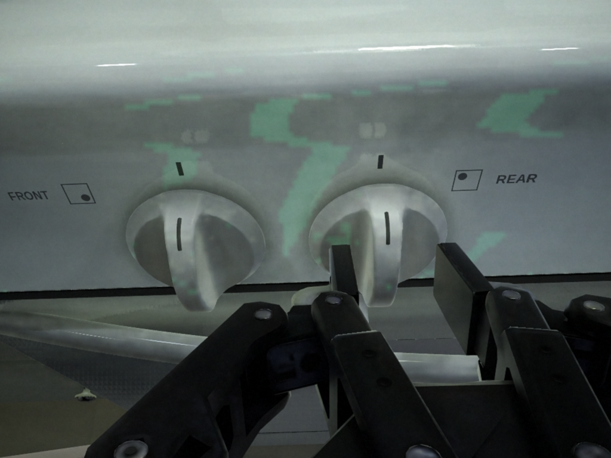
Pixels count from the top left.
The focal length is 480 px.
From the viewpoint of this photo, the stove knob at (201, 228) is 0.18 meters away.
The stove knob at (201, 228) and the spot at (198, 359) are 0.08 meters apart.
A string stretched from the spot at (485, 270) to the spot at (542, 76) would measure 0.10 meters.
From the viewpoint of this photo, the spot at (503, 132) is 0.17 meters away.
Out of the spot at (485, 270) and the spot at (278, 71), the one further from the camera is the spot at (485, 270).
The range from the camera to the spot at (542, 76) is 0.15 meters.
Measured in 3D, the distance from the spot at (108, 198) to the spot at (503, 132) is 0.15 meters.
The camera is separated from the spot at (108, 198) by 0.18 meters.
